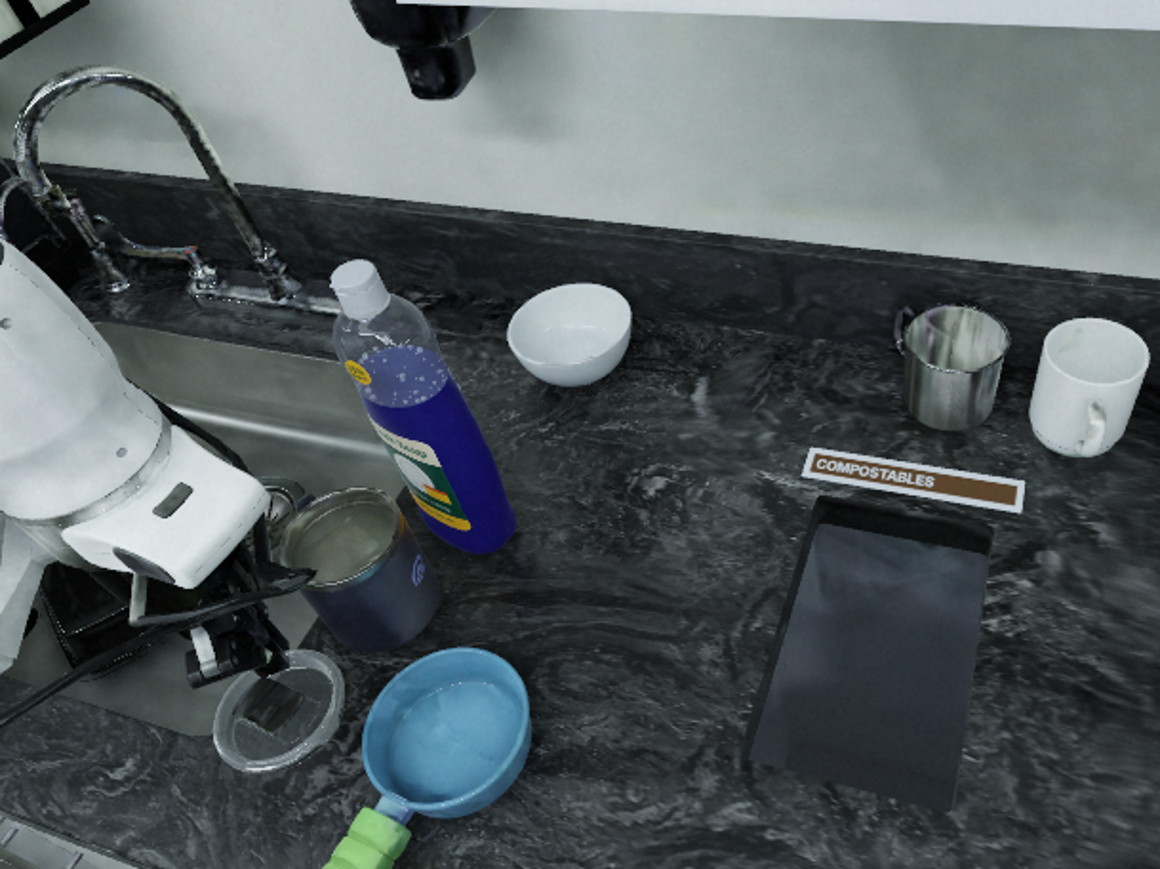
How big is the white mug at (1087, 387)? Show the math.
Physical size ≈ 11.4 cm
Endpoints: (1070, 457), (1104, 320)
Apparent size = √((1104 − 1070)² + (457 − 320)²) = 141 px
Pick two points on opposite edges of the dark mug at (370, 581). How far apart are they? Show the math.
Physical size ≈ 13.6 cm
Endpoints: (312, 493), (409, 640)
Apparent size = √((409 − 312)² + (640 − 493)²) = 176 px
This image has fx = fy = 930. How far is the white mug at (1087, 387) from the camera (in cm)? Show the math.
Depth = focal length × physical size / apparent size = 930 × 11.4 / 141 = 75.2 cm
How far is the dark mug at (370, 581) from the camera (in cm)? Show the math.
Depth = focal length × physical size / apparent size = 930 × 13.6 / 176 = 71.9 cm
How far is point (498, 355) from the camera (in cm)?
94.1
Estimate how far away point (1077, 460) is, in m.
0.77
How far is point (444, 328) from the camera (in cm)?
97.8
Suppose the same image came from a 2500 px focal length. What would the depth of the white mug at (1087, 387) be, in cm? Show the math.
Depth = focal length × physical size / apparent size = 2500 × 11.4 / 141 = 202.1 cm
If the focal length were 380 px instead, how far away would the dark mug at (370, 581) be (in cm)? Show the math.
Depth = focal length × physical size / apparent size = 380 × 13.6 / 176 = 29.4 cm
